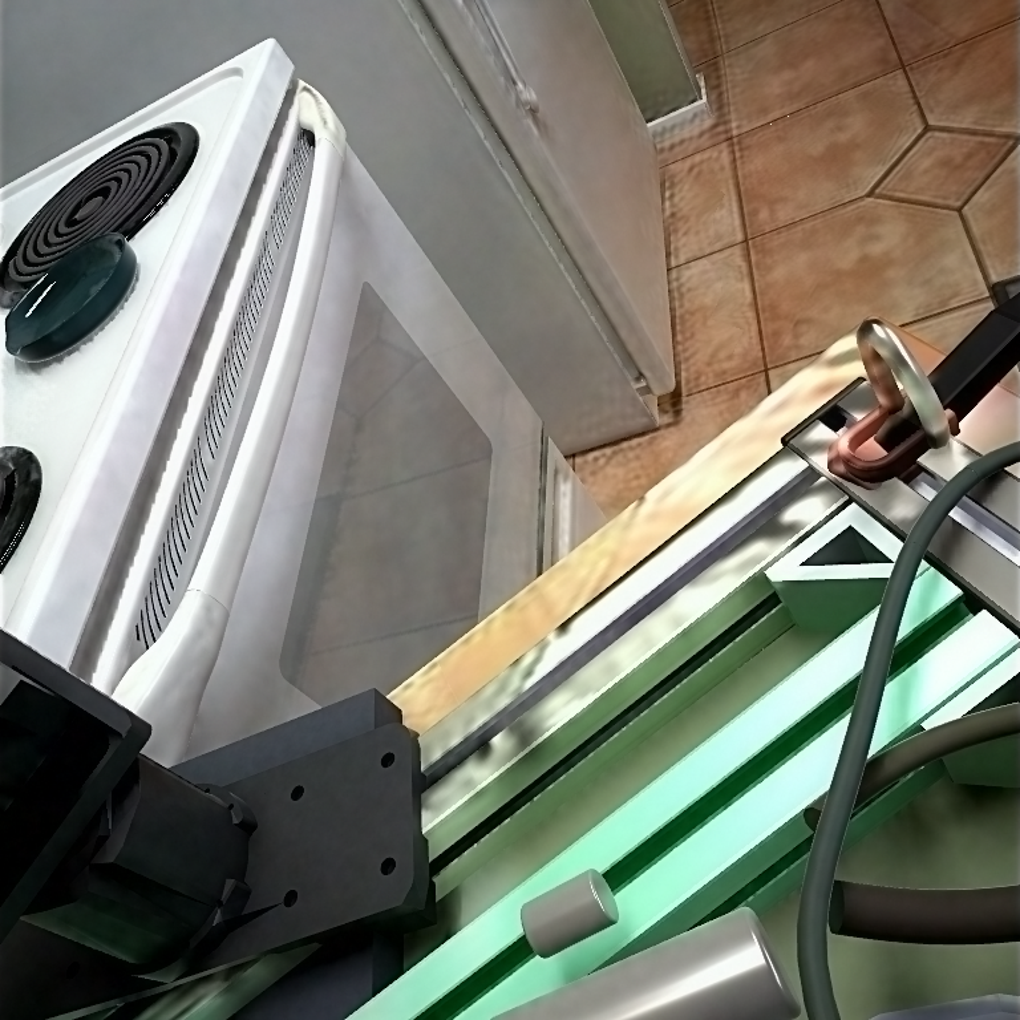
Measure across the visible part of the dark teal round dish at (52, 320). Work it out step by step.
Physical span ≈ 12.4 cm
Edge pixels: (14, 356), (127, 243)
Span in the image = √((127 - 14)² + (356 - 243)²) = 160 px
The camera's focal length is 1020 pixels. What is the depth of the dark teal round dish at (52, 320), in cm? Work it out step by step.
Depth = focal length · physical span / span in the image = 1020 · 12.4 / 160 = 79.0 cm
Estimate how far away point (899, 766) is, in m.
0.263
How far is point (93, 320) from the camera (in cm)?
77.4
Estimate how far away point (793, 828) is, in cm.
29.0
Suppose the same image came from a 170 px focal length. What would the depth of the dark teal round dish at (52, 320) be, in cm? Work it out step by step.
Depth = focal length · physical span / span in the image = 170 · 12.4 / 160 = 13.2 cm
